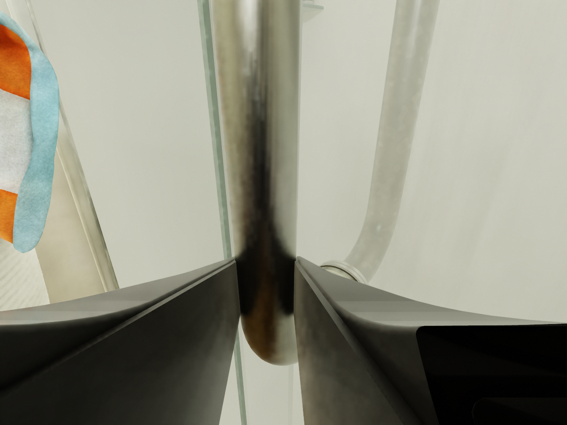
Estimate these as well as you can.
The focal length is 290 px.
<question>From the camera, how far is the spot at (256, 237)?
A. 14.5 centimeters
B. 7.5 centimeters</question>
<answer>B.</answer>
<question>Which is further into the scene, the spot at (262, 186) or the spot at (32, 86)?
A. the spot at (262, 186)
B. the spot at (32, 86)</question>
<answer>B.</answer>
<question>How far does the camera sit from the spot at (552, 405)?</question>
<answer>1.6 centimeters</answer>
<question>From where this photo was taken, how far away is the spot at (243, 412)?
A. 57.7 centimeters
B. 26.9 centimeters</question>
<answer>B.</answer>
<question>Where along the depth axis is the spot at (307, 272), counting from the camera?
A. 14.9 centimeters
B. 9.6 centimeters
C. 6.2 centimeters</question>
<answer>C.</answer>
